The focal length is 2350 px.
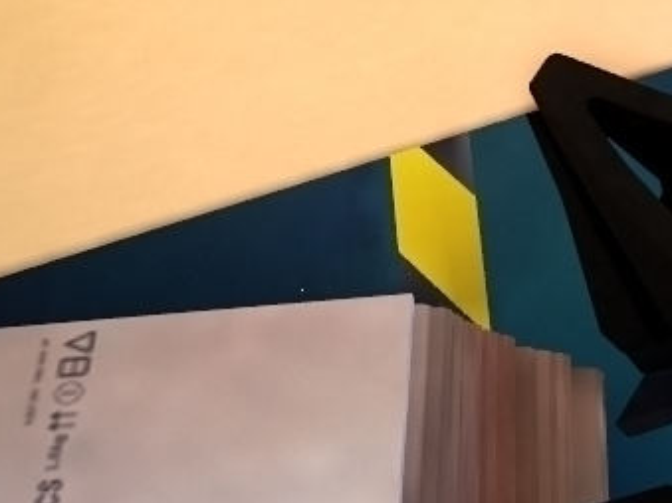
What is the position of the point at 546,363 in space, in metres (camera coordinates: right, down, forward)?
(0.082, 0.044, 0.926)

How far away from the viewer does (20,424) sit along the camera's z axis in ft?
2.856

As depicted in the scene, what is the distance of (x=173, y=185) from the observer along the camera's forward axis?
572 millimetres

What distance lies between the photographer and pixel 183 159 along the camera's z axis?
575mm

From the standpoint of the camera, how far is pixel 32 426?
0.868 m

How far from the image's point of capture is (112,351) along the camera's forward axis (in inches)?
34.95

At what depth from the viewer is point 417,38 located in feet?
2.038

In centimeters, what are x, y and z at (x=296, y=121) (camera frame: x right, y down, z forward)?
(-1.0, -3.3, 59.5)

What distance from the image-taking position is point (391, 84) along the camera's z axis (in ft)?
2.011

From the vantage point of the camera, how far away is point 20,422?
87.1 centimetres

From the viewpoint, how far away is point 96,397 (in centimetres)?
87.3
